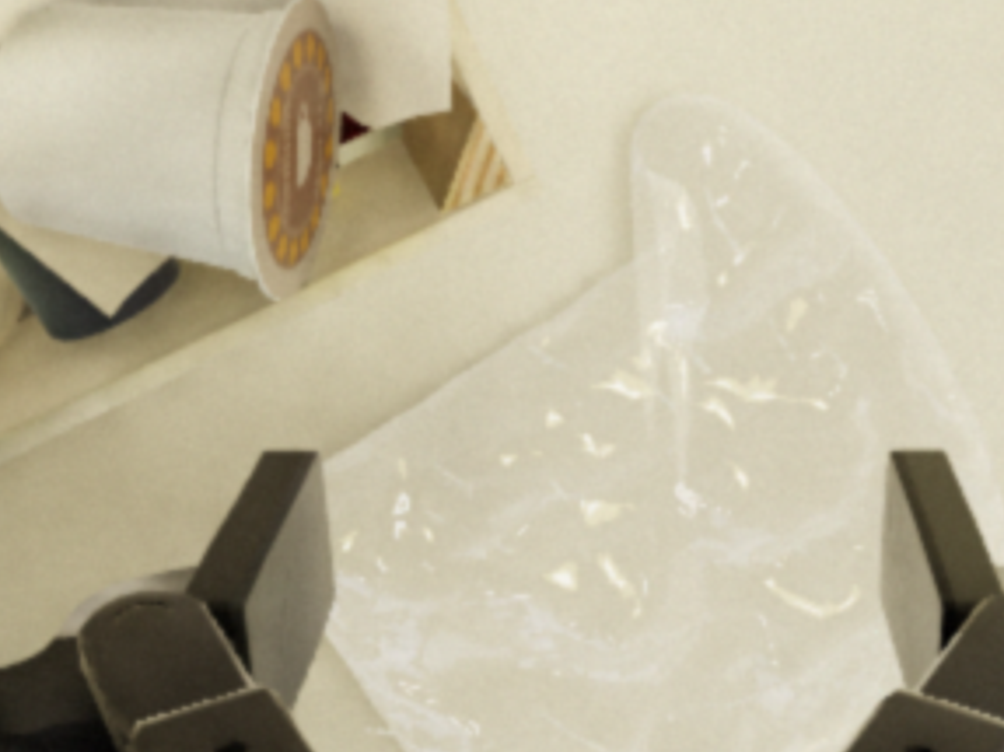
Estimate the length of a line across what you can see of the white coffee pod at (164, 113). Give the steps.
Physical size ~ 3.9 cm
Opposite edges: (164, 10), (164, 254)
Apparent size = 254 - 10 = 244 px
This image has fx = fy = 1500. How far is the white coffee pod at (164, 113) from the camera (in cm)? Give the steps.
Distance = focal length * physical size / apparent size = 1500 * 3.9 / 244 = 24.0 cm
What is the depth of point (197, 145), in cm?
23.1
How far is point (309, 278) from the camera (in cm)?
27.0
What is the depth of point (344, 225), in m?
0.286
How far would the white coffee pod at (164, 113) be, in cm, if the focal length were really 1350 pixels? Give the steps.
Distance = focal length * physical size / apparent size = 1350 * 3.9 / 244 = 21.6 cm
